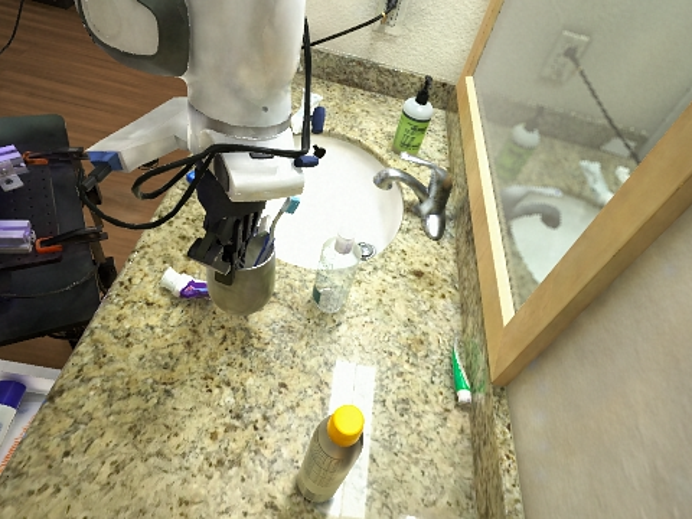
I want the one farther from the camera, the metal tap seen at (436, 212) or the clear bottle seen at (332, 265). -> the metal tap
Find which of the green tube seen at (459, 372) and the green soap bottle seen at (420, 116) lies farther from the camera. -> the green soap bottle
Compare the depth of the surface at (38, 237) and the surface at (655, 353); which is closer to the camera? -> the surface at (655, 353)
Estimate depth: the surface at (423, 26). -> roughly 1095 mm
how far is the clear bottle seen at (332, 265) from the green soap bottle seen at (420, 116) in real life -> roughly 489 mm
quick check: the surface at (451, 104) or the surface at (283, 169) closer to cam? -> the surface at (283, 169)
